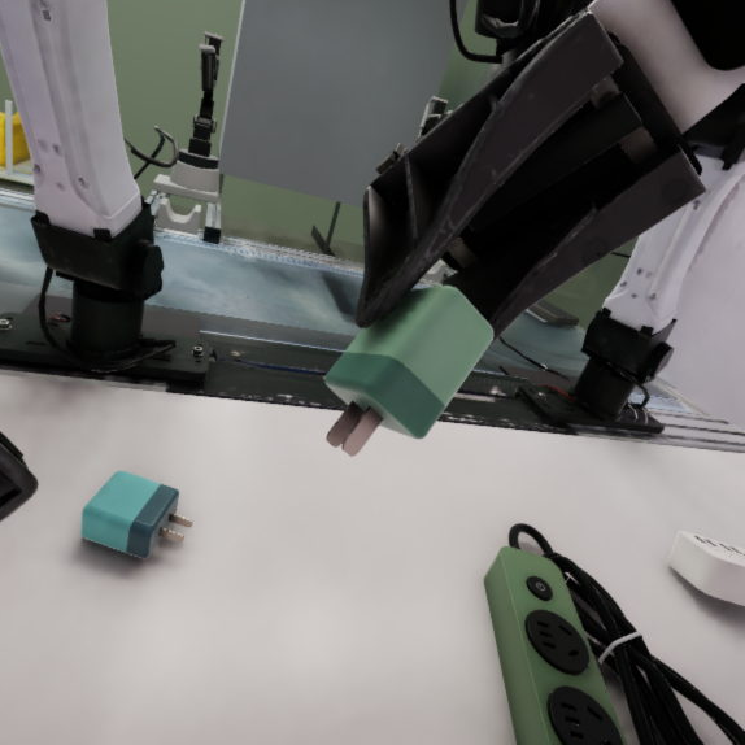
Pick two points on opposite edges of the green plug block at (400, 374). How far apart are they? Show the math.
Actual size: about 6.1 cm
Edges: (341, 449), (463, 295)
Apparent size = sqrt((463 - 341)^2 + (449 - 295)^2) = 196 px
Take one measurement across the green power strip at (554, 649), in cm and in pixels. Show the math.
Actual size: about 5.6 cm
Edges: (501, 670), (586, 637)
Apparent size = sqrt((586 - 501)^2 + (670 - 637)^2) = 91 px
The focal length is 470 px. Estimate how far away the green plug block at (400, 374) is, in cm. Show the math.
Distance from the camera = focal length * actual size / apparent size = 470 * 6.1 / 196 = 14.6 cm
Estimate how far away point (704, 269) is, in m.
0.853
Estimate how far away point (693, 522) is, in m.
0.485
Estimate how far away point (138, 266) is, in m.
0.392
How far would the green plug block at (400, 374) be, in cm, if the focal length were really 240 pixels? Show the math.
Distance from the camera = focal length * actual size / apparent size = 240 * 6.1 / 196 = 7.5 cm
